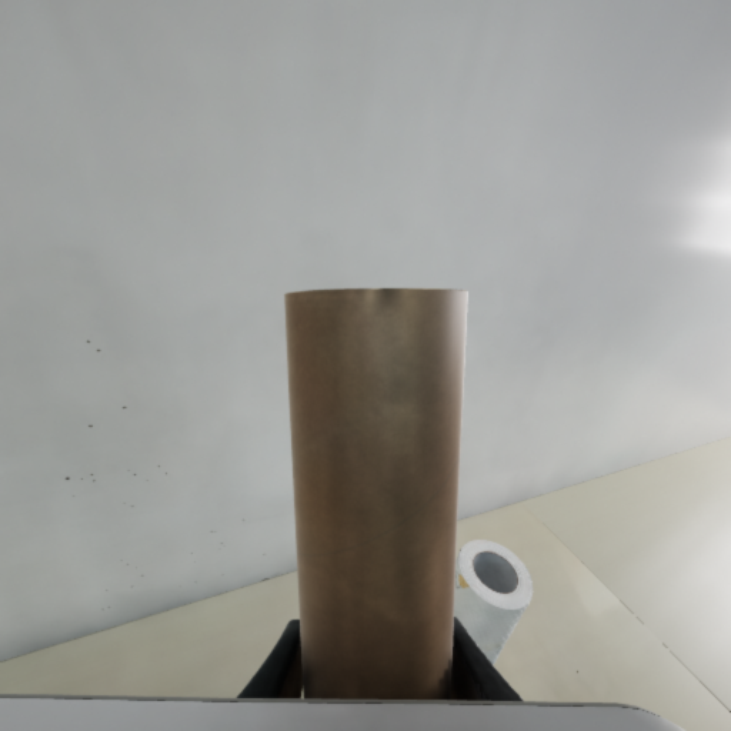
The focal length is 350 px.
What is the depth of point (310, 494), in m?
0.090
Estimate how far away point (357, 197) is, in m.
0.361
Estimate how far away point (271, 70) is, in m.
0.288
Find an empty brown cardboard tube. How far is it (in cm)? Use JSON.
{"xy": [406, 469], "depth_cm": 8.2}
